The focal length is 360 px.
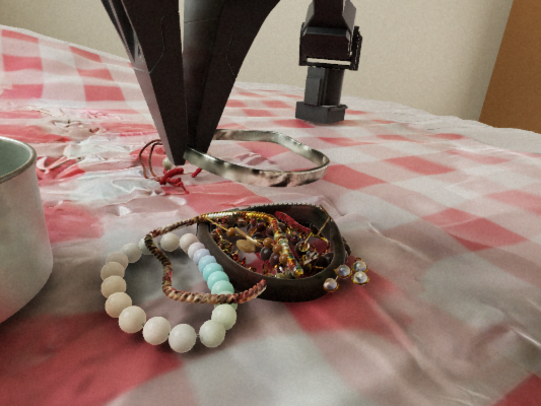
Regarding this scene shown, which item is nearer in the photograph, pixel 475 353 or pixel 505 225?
pixel 475 353

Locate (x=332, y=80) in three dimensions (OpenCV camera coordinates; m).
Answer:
(0.095, -0.187, 0.547)

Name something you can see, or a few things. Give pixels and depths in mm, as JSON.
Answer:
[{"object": "braided bracelet", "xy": [214, 298], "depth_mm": 133}, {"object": "beaded bracelet", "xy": [220, 322], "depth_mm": 128}, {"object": "silver bangle", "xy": [252, 179], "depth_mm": 119}]

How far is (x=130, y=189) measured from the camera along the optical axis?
10.21 inches

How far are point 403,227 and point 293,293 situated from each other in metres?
0.111

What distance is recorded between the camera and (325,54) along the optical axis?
51.7 centimetres

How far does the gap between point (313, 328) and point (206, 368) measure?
4.3cm

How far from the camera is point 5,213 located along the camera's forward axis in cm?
12.4

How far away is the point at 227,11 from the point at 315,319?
0.377 feet

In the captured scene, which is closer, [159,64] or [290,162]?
[159,64]

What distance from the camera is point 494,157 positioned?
0.438 metres

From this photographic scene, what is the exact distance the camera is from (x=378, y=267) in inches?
7.24

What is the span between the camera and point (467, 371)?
0.406 ft

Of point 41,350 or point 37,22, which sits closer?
point 41,350

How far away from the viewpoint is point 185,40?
0.458 ft

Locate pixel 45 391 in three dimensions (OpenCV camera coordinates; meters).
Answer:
(-0.066, 0.056, 0.107)

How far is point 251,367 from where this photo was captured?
0.118 meters

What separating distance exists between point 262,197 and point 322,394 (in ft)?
0.533
